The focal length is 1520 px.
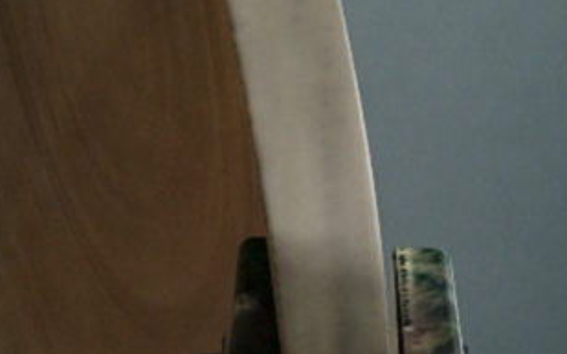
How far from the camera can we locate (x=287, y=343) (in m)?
0.152

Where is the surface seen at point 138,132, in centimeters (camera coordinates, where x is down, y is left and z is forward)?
(-0.8, 2.7, 28.8)

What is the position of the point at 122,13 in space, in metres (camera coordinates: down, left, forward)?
(-0.030, 0.030, 0.281)

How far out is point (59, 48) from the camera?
1.056 ft

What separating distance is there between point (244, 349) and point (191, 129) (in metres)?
0.103

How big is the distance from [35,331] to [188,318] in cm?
9.3

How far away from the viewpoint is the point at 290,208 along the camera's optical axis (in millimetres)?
148

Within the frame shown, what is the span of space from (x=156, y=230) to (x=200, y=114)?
0.146 ft

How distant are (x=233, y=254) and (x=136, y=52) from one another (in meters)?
0.051

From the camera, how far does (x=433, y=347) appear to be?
0.160 meters

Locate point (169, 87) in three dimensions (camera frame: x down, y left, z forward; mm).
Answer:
(-16, 20, 265)

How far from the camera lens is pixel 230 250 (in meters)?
0.249

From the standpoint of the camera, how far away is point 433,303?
16.9cm

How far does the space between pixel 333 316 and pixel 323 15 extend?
1.19 inches

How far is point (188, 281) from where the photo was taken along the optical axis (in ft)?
0.909

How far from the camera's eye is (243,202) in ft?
0.774

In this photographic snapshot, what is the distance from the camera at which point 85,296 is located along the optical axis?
1.104ft
